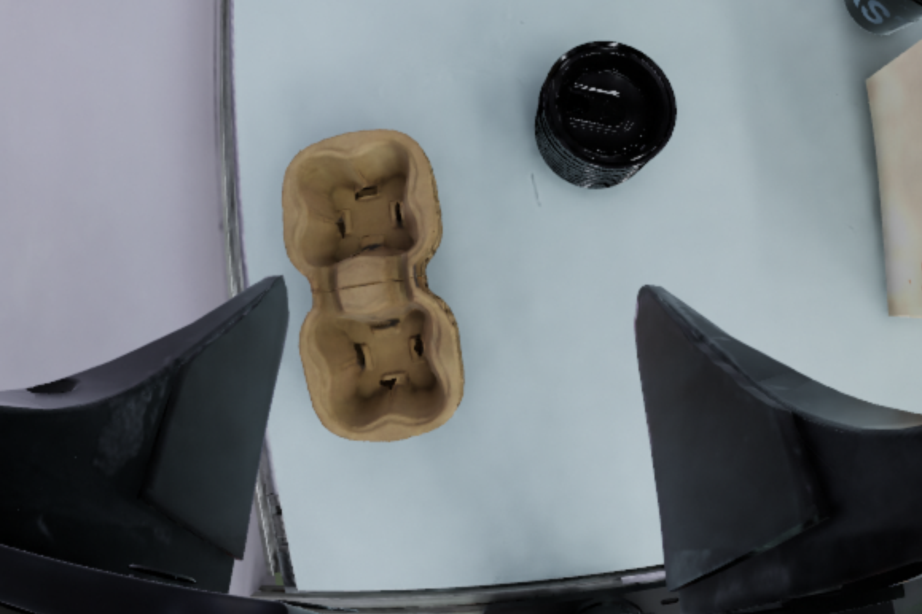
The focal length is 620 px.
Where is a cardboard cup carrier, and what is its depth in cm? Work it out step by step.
Pixel: (349, 388)
Endpoints: (345, 133), (392, 441)
Size in pixels = √((392 - 345)² + (441 - 133)²) = 312 px
True size ≈ 21.5 cm
Depth = focal length · true size / size in pixels = 620 · 21.5 / 312 = 42.7 cm
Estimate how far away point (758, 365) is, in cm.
9.6
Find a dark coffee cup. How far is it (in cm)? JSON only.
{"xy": [886, 3], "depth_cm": 38.4}
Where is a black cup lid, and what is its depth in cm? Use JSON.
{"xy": [629, 97], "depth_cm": 40.3}
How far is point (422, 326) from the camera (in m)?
0.45
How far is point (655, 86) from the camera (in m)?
0.39
